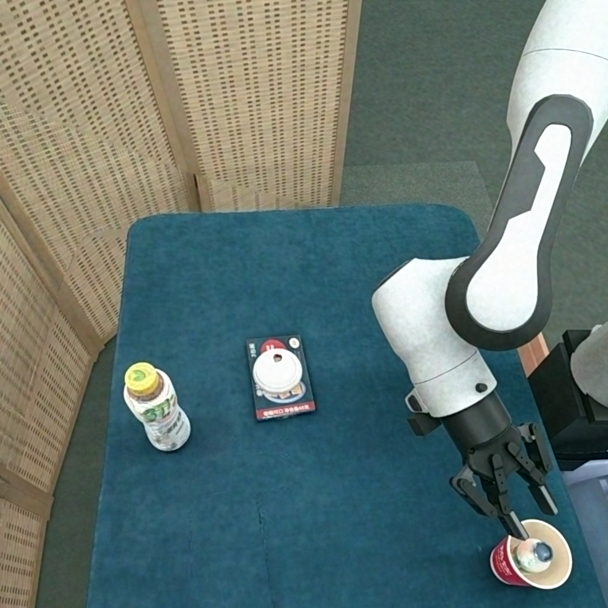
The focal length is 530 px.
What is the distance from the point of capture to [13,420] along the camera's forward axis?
1247mm

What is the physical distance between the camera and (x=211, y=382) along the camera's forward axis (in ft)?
2.94

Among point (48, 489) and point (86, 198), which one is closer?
point (86, 198)

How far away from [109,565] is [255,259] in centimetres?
57.4

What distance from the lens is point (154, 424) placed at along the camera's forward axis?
732mm

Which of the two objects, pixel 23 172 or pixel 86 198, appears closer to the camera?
pixel 23 172

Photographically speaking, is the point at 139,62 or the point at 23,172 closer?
the point at 23,172

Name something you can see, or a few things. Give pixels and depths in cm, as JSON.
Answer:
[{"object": "white bottle", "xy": [163, 415], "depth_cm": 71.7}]

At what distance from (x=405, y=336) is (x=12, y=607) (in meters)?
1.20

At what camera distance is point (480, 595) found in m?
0.73

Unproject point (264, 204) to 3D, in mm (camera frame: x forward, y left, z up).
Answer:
(1832, 137, 345)

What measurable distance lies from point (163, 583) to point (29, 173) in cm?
90.1

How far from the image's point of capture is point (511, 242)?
1.656 feet

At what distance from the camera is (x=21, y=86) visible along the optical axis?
3.430 ft

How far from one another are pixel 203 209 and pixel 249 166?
22.5cm

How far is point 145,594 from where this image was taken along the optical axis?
2.370 ft

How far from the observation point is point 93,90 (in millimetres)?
1188

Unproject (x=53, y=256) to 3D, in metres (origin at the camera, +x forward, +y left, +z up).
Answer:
(1.346, 0.641, 0.121)
